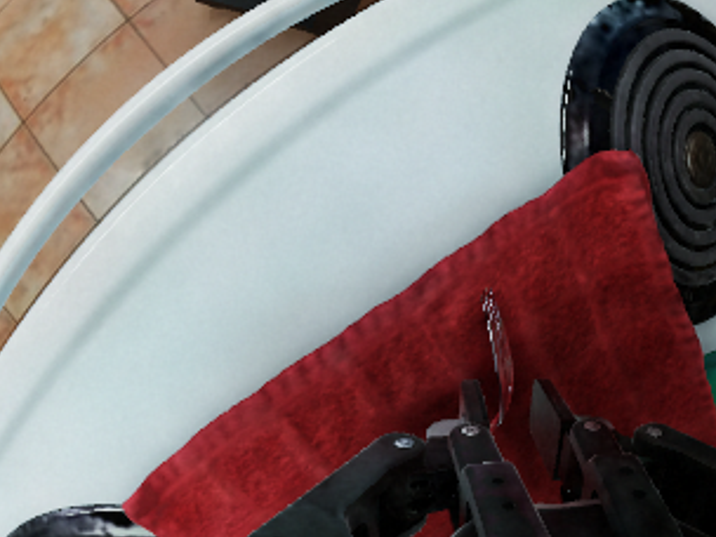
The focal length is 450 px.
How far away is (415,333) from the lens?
0.171 m

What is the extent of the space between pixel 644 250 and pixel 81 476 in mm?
271

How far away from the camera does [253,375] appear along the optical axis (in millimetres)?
168

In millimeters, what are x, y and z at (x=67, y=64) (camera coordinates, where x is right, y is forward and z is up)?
(-737, 902, 528)

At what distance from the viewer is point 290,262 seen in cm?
16.5

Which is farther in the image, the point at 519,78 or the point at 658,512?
the point at 519,78

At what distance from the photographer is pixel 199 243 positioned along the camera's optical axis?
0.158 metres

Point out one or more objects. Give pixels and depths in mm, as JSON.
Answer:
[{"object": "fork", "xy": [500, 366], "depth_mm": 156}]

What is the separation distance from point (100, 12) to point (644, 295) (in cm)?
126.4

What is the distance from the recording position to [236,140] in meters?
0.151

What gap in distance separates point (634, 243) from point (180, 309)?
191mm

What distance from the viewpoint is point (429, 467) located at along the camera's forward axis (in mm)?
106

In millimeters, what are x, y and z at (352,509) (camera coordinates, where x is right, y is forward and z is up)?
(-2, 85, -50)

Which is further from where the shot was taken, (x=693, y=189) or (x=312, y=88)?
(x=693, y=189)

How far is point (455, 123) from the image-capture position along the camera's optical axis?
169 mm

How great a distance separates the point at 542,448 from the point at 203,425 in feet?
0.424

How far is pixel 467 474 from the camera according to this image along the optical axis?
3.43 inches

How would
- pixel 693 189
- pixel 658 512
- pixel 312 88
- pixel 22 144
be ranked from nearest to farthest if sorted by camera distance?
pixel 658 512
pixel 312 88
pixel 693 189
pixel 22 144
